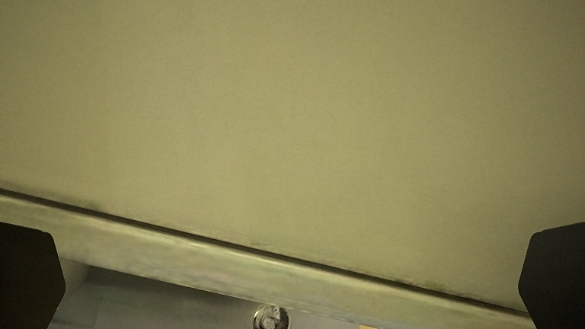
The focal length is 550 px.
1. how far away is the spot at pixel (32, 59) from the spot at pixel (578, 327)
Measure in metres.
0.133 metres.
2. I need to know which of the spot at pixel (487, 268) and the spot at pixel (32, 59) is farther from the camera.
The spot at pixel (487, 268).
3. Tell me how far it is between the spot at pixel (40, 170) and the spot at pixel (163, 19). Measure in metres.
0.054 metres.
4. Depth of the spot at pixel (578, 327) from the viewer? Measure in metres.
0.071 metres.
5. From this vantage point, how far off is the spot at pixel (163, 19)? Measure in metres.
0.139 metres.
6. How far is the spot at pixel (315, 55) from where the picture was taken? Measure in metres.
0.145 metres.
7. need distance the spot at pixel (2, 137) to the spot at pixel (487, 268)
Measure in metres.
0.144 metres.
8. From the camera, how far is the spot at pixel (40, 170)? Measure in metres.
0.150 metres.
